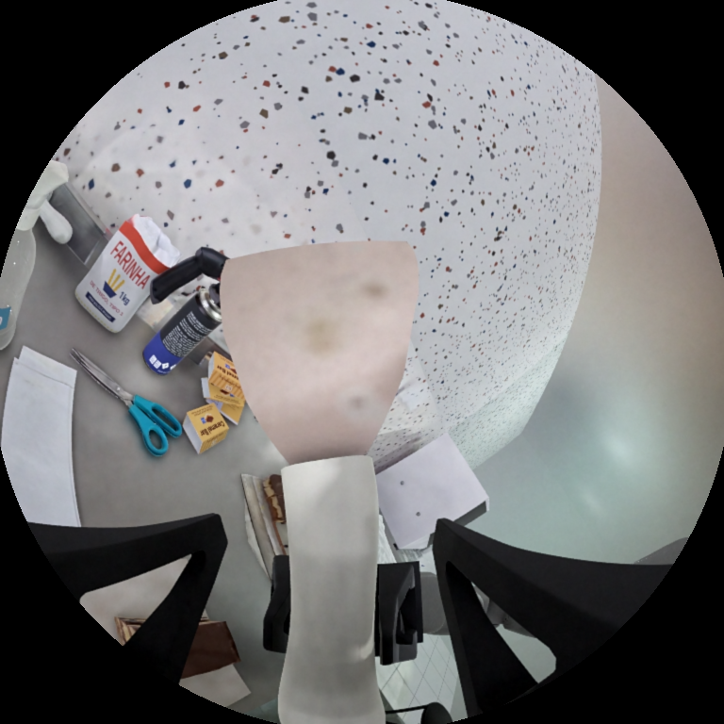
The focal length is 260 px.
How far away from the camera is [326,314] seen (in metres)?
0.124

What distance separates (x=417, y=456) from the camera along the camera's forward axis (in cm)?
125.1

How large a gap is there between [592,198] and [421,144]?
1047mm

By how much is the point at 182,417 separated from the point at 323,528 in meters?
0.431

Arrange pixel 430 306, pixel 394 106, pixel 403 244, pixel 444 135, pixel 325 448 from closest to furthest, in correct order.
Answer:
pixel 325 448
pixel 403 244
pixel 394 106
pixel 444 135
pixel 430 306

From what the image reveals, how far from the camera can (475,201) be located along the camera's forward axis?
21.42 inches

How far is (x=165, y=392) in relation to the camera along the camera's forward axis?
0.354m

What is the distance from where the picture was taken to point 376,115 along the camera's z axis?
1.083 feet

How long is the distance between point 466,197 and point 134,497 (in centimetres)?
87.2

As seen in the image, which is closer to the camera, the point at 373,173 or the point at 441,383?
the point at 373,173

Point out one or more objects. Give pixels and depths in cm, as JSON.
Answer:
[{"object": "teal handled scissors", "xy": [125, 397], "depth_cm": 25.6}, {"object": "paper sheet", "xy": [72, 380], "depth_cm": 17.3}]

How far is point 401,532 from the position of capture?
3.457 ft

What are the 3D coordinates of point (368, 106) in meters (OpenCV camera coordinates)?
(0.012, -0.484, 0.311)

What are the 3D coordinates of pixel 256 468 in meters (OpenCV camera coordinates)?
(-0.224, 0.228, 0.482)

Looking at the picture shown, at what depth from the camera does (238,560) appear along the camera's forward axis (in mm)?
273

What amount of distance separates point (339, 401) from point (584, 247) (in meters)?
1.567

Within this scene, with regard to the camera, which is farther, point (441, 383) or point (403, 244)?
point (441, 383)

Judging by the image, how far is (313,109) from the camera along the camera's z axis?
0.951 feet
